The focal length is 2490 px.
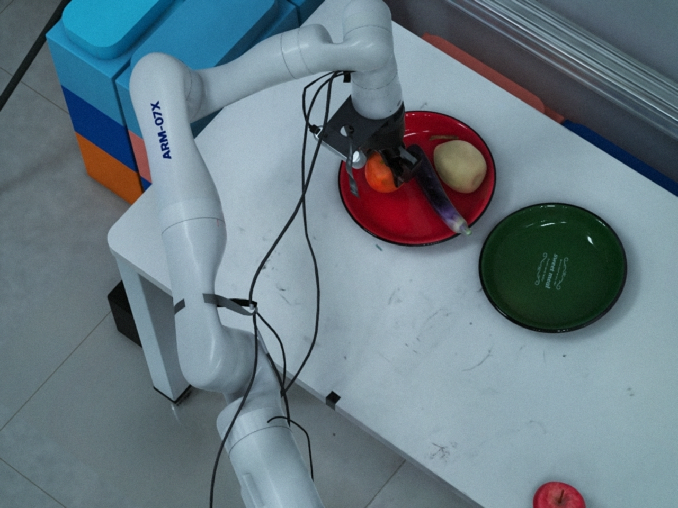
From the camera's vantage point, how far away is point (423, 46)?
4020 mm

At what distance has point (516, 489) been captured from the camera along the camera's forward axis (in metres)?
3.630

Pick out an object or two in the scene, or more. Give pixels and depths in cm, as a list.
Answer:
- multicolored block [87, 123]: 437.0 cm
- green plate [542, 292]: 378.1 cm
- purple eggplant [421, 179]: 384.2 cm

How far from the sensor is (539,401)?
3696 mm

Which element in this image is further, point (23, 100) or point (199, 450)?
point (23, 100)

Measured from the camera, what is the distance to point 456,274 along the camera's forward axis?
381.1 cm

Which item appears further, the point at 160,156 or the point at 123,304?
the point at 123,304

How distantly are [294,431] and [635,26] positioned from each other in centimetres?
93.0

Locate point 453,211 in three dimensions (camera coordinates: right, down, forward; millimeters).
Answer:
(175, -64, 3794)

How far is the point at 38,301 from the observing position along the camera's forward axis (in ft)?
14.624

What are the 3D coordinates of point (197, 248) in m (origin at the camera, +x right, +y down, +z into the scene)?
(-0.197, -0.007, 3.468)

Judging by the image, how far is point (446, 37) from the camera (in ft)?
14.465

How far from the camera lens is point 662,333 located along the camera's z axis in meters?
3.738

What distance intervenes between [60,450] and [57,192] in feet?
1.711

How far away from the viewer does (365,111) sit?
363.6 cm

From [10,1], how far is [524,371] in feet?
5.068

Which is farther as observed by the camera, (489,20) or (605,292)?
(489,20)

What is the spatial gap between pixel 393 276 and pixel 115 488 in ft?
2.444
